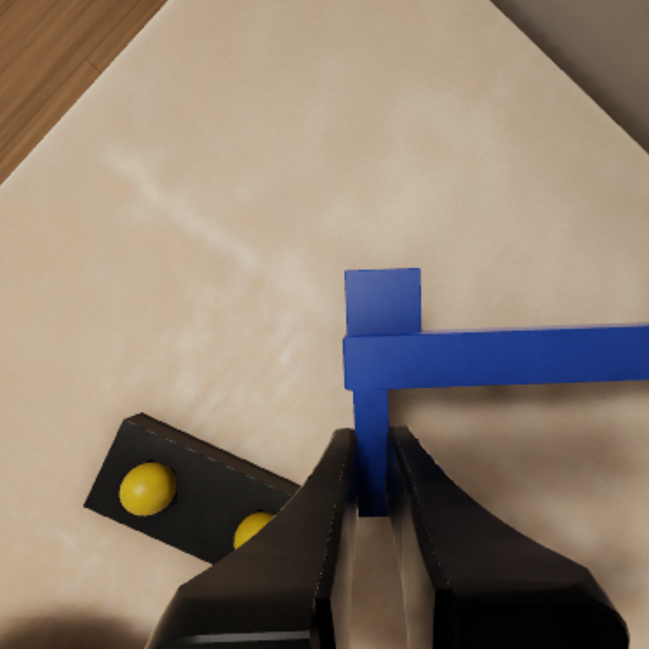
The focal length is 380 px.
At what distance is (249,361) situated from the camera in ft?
0.513

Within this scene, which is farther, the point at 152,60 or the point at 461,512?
the point at 152,60

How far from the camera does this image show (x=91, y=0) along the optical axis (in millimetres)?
969

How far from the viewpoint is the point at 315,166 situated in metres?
0.157

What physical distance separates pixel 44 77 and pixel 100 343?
1.125 meters

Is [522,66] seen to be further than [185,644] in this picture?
Yes

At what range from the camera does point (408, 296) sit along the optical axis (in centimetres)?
11.0

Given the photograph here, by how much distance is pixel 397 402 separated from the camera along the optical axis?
15.1 cm

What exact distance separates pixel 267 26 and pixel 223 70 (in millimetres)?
24

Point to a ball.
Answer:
[136, 489]

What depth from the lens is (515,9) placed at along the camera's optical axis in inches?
6.17

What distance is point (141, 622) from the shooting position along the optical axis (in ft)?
0.516

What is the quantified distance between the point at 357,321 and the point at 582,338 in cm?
6.3

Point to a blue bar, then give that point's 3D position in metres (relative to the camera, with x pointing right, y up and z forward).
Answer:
(378, 301), at (0.016, 0.006, 0.111)

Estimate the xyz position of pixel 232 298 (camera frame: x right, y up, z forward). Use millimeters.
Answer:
(-36, 10, 158)

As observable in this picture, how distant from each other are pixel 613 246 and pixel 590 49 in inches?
2.99

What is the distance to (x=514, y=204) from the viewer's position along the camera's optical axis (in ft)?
0.489

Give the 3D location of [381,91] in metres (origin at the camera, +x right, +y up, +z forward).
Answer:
(0.024, 0.092, 0.155)
